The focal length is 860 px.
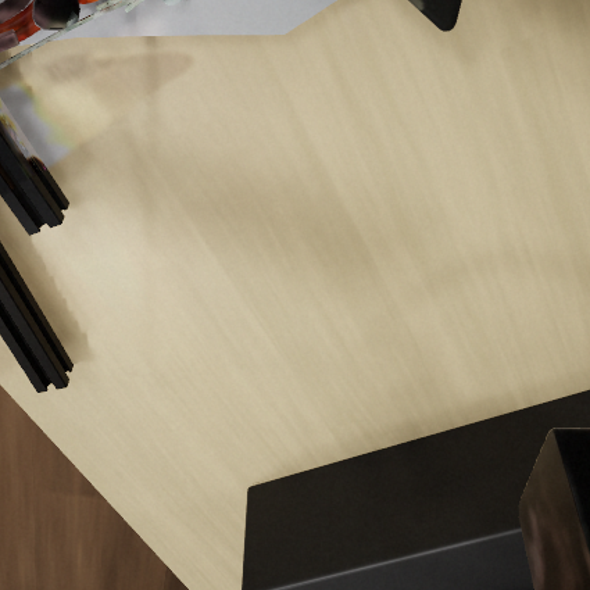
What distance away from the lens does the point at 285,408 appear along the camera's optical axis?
1.860 ft

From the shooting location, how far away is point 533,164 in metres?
0.45

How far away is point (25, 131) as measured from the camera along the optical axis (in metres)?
0.44

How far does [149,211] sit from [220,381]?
134mm

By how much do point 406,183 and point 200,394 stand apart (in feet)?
0.66

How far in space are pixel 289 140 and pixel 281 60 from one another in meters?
0.04

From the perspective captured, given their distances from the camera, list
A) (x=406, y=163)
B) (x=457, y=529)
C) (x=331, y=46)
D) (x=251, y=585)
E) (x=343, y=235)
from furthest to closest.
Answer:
1. (x=251, y=585)
2. (x=457, y=529)
3. (x=343, y=235)
4. (x=406, y=163)
5. (x=331, y=46)

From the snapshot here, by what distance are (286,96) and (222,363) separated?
18.7cm

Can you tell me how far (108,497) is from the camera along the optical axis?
629mm

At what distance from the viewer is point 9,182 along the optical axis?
421 mm

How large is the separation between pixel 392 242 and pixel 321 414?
0.14 metres

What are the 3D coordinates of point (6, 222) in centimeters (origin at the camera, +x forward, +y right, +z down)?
(47.3, -16.0, -4.0)

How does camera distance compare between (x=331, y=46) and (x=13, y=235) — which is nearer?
(x=331, y=46)

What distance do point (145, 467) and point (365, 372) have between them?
178 mm

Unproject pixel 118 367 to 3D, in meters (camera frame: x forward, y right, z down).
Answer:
(0.544, -0.112, 0.046)

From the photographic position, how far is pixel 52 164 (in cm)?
44.9

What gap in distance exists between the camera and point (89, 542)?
194.3cm

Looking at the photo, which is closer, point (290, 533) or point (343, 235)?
point (343, 235)

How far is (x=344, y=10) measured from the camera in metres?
0.40

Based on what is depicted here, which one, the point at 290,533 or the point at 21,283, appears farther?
the point at 290,533

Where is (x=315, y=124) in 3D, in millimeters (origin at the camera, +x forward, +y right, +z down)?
(434, 10, -86)

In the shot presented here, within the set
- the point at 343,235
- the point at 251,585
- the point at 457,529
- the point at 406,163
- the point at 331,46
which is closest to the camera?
the point at 331,46

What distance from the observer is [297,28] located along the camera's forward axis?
40.2cm
